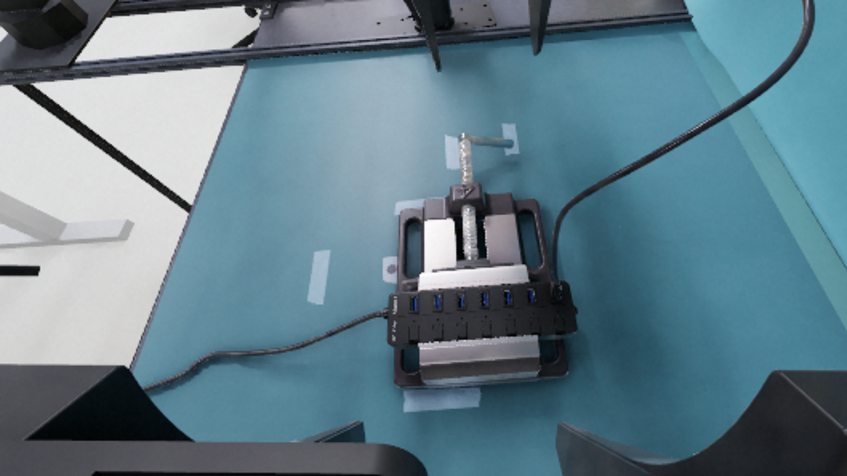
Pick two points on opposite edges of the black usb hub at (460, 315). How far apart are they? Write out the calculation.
Physical span ~ 16.4 cm
Endpoints: (387, 321), (576, 308)
Apparent span = sqrt((576 - 387)**2 + (321 - 308)**2) = 189 px
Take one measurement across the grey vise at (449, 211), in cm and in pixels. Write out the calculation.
Physical span ~ 16.3 cm
Endpoints: (398, 215), (539, 205)
Apparent span = sqrt((539 - 398)**2 + (215 - 205)**2) = 141 px
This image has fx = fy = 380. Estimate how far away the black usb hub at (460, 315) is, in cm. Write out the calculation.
Depth = focal length * physical span / apparent span = 380 * 16.4 / 189 = 33.0 cm
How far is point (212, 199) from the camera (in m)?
0.477
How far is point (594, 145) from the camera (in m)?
0.484
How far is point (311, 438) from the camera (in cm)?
10.7
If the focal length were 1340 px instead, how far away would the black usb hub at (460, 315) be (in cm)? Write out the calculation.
Depth = focal length * physical span / apparent span = 1340 * 16.4 / 189 = 116.3 cm
